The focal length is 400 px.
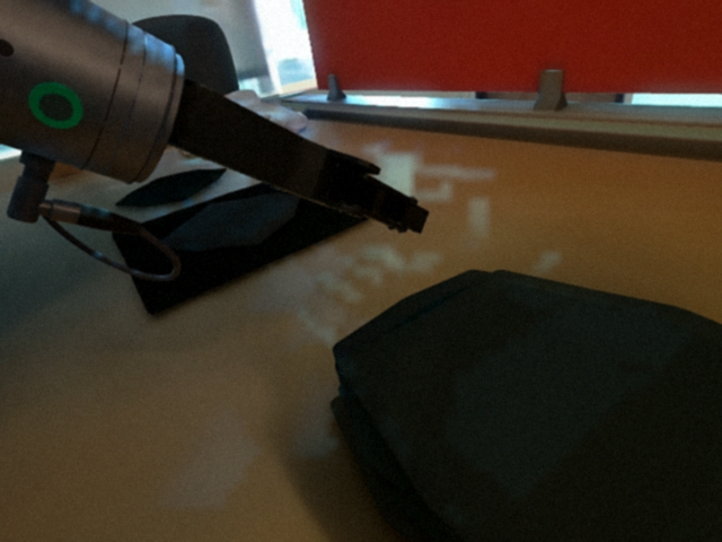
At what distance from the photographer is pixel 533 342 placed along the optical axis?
0.212 meters

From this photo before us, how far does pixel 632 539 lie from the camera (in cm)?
13.3

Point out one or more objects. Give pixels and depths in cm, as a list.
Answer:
- dark grey polygonal sheet [202, 234]: 55.2 cm

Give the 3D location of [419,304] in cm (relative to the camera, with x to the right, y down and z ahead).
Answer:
(4.0, 2.3, 27.5)

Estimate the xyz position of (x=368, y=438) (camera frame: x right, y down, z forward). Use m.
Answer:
(0.004, 0.081, 0.193)

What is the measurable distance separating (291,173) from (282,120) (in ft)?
3.408

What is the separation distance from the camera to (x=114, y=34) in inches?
5.15

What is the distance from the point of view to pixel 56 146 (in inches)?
5.24

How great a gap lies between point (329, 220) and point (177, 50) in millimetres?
1535

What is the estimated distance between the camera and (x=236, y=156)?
168 mm

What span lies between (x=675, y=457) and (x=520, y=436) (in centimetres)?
5.6

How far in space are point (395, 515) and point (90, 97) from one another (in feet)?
0.732

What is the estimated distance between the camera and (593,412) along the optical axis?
0.171 m

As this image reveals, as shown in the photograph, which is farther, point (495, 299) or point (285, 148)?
point (495, 299)

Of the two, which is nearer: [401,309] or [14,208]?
[14,208]

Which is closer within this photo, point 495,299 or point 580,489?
point 580,489

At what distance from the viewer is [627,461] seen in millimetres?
153

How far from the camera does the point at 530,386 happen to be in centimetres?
18.8
